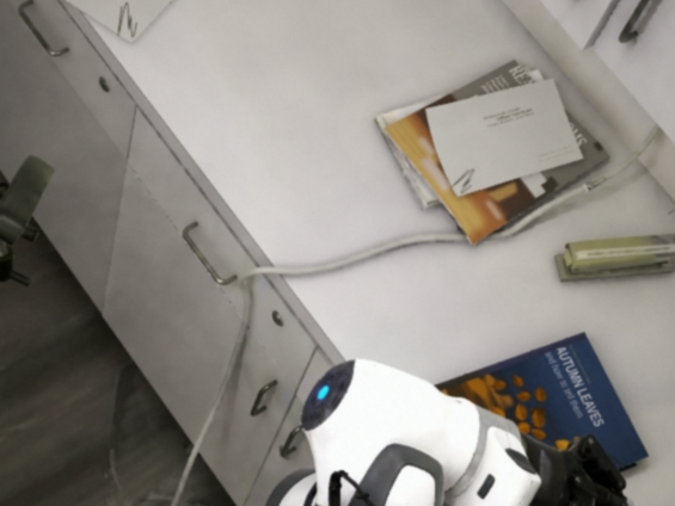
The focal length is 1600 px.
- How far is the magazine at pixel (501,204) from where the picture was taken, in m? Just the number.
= 2.28
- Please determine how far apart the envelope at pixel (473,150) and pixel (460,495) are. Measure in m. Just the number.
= 1.03
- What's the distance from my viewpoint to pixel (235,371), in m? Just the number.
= 2.50
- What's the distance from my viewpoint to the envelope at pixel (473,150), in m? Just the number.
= 2.31
